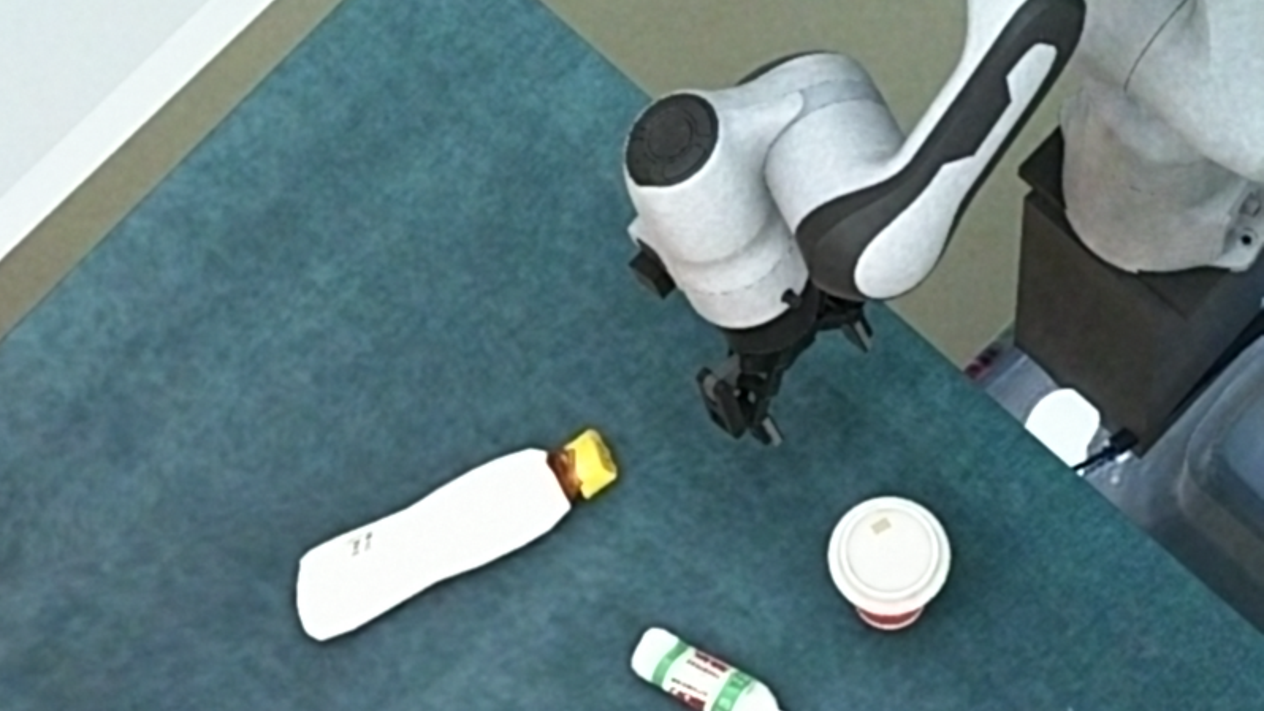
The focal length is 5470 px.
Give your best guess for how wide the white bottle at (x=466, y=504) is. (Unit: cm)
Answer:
6 centimeters.
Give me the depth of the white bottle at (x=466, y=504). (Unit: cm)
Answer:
404 centimeters.
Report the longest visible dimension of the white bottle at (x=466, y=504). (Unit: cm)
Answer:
23 centimeters.
